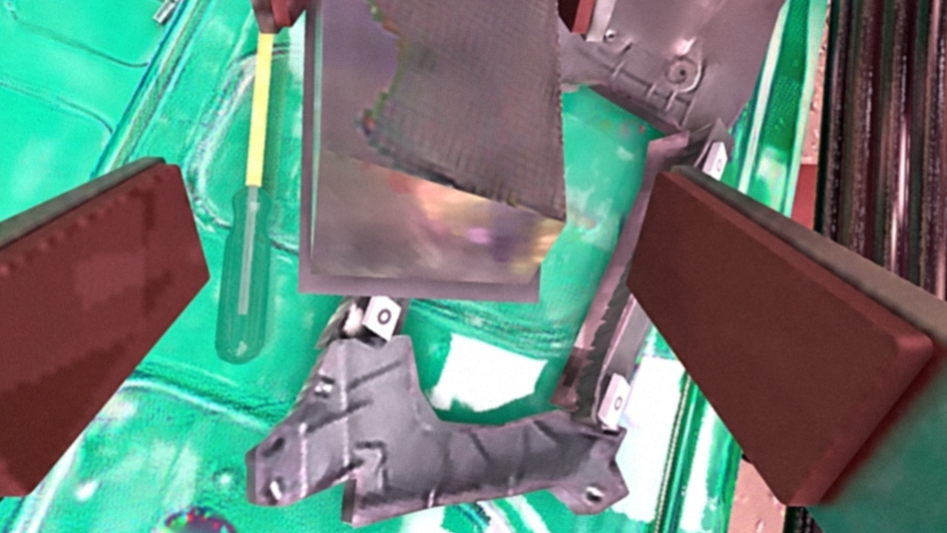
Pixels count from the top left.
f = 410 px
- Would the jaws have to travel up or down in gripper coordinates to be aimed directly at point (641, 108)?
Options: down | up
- down
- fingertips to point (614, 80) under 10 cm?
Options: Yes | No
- No
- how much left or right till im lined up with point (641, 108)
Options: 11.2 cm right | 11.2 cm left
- 11.2 cm right
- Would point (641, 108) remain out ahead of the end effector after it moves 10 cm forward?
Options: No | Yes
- Yes
